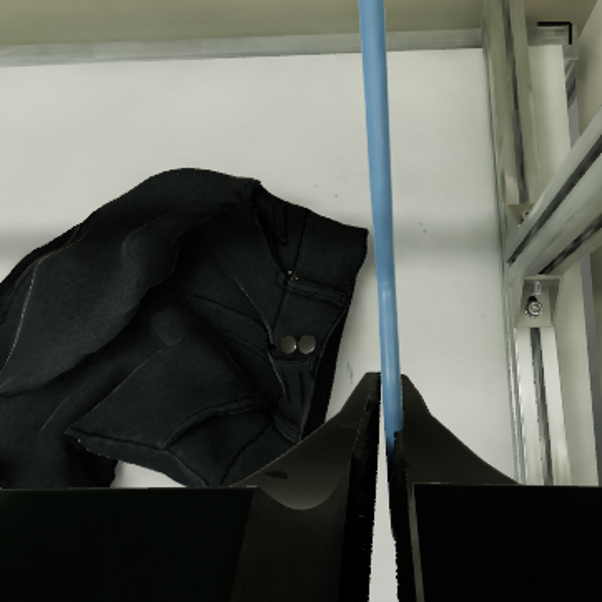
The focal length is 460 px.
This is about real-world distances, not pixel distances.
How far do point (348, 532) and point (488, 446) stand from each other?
1.320ft

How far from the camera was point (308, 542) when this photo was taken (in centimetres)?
4.7

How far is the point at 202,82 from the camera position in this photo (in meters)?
0.58

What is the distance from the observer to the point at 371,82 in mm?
73

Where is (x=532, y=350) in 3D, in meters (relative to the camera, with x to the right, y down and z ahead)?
(0.223, 0.047, 0.401)

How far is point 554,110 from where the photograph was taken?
18.65 inches

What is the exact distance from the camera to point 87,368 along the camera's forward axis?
1.676 feet

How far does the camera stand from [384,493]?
1.417ft

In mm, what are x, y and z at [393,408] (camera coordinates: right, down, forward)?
(20, 22, 91)

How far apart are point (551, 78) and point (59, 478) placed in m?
0.64

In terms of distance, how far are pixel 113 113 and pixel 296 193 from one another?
0.25 meters

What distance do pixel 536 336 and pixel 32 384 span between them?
18.69 inches

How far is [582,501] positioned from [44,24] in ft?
2.54

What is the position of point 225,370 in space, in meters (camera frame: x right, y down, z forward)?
(-0.061, 0.066, 0.453)

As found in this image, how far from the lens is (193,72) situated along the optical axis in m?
0.58

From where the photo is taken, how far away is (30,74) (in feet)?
2.08

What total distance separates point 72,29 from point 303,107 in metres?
0.32

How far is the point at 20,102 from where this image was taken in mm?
626
